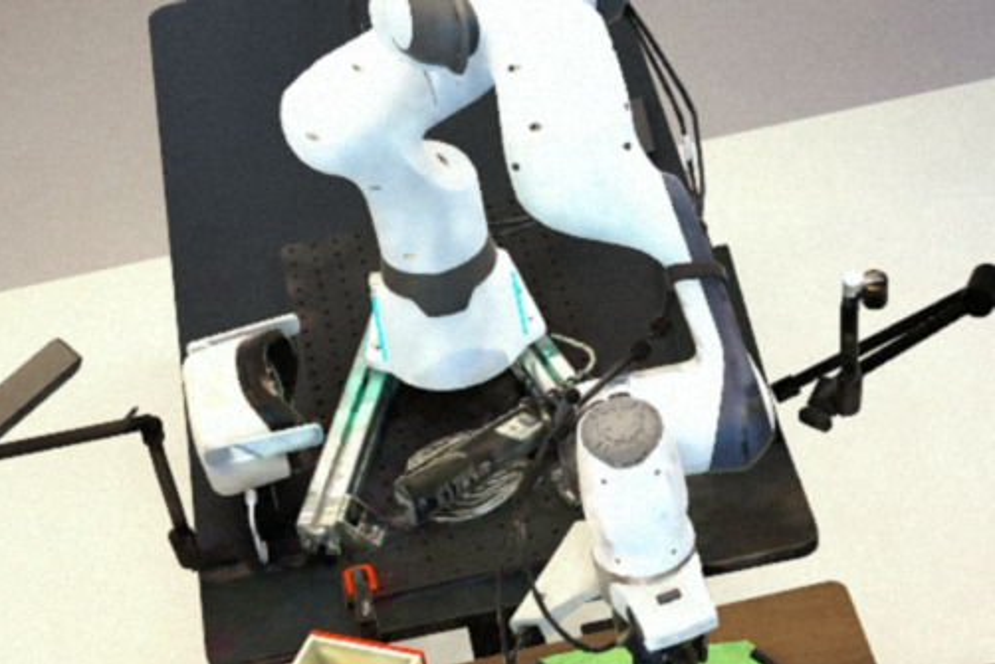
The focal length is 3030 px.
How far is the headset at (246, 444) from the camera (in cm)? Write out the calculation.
True size ≈ 12.5 cm
Endpoints: (198, 455), (320, 428)
Size in pixels = sqrt((320 - 198)^2 + (455 - 428)^2) = 125 px
Distance = focal length * true size / size in pixels = 3030 * 12.5 / 125 = 303.0 cm
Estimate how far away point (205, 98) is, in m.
3.67
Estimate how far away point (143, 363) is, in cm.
452.1
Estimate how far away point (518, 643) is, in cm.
257.3
